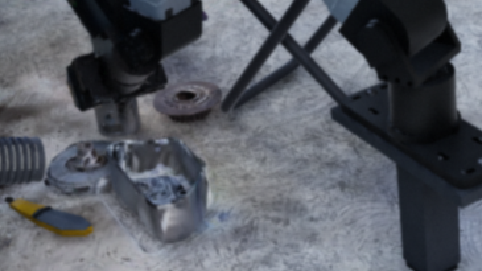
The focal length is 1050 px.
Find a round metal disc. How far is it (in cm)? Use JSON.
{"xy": [182, 105], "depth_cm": 139.5}
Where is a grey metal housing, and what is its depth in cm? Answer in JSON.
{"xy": [181, 180], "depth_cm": 127.0}
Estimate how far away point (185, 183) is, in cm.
126.4
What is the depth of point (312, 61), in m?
1.266
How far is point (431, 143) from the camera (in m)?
0.970
